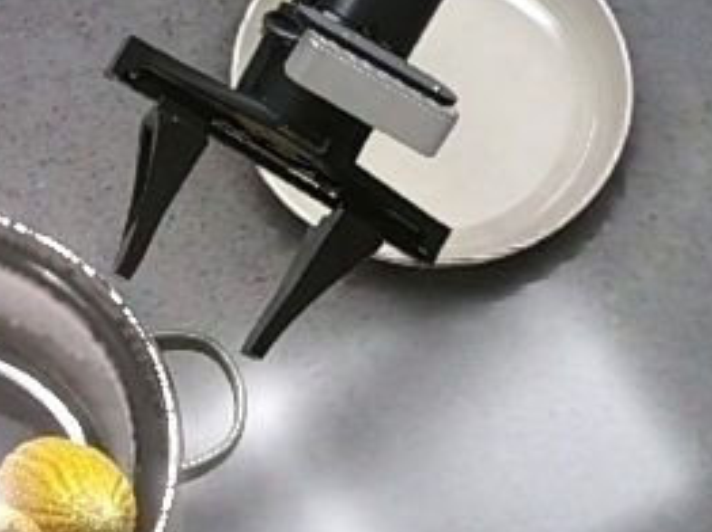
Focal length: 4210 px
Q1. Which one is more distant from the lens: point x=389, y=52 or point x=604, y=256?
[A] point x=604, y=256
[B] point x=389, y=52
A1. A

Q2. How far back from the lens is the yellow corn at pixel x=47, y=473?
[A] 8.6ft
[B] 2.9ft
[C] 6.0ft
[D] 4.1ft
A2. C

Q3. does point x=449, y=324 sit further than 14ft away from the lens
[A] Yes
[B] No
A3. B

